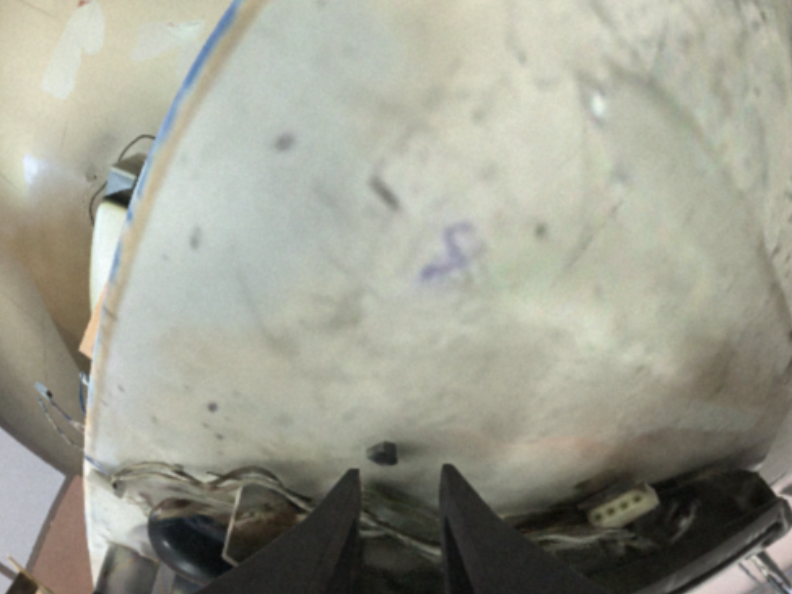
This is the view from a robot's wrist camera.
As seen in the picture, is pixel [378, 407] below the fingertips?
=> No.
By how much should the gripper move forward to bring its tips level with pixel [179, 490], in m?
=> About 0.022 meters.
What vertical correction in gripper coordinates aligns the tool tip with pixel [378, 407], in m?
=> 0.024 meters up.
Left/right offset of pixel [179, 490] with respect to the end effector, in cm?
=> 10.2 centimeters left.
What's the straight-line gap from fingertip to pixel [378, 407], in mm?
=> About 25 millimeters.
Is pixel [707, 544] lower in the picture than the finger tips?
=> Yes.
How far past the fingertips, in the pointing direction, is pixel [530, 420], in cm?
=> About 0.8 centimeters.
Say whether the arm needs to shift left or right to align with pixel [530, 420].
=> Right.
